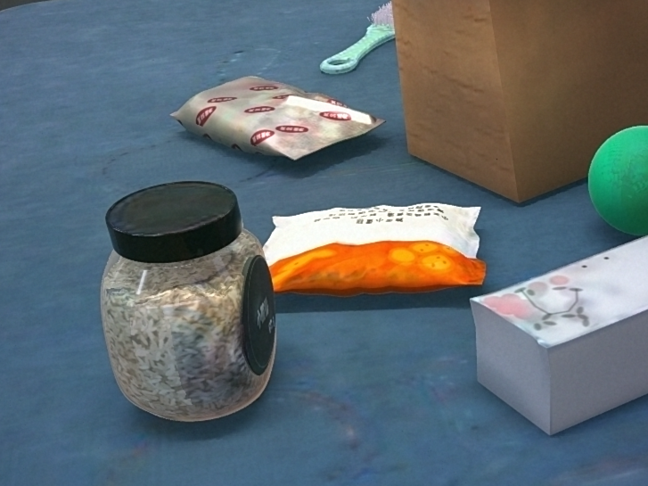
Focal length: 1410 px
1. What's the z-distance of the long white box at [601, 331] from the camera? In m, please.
roughly 0.632m
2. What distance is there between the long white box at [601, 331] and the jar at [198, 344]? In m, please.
roughly 0.183m
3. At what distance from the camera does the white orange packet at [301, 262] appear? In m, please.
roughly 0.784m
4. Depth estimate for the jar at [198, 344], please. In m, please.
roughly 0.648m
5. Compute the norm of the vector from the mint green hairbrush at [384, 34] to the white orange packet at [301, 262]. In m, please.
roughly 0.476m
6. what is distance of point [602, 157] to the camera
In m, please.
roughly 0.794m
